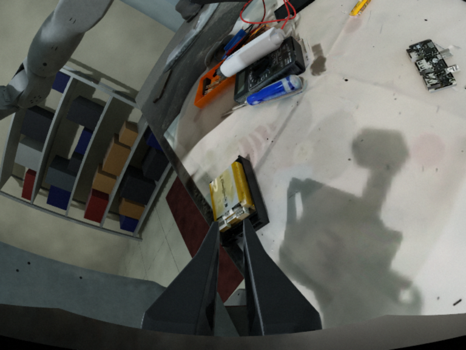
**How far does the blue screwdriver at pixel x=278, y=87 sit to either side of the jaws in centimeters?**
Right by 5.9 cm.

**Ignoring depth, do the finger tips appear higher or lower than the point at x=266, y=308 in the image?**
Higher.

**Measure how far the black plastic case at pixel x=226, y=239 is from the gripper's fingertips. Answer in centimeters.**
13.6 cm.

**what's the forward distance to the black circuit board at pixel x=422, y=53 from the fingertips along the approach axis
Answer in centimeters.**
10.2 cm.

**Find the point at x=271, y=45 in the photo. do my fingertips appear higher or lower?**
Lower.

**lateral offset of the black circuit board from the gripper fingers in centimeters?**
Right by 18.3 cm.

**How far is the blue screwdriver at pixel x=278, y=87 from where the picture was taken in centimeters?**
27.6 cm.

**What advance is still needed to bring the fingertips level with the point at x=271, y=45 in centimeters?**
24.2 cm.

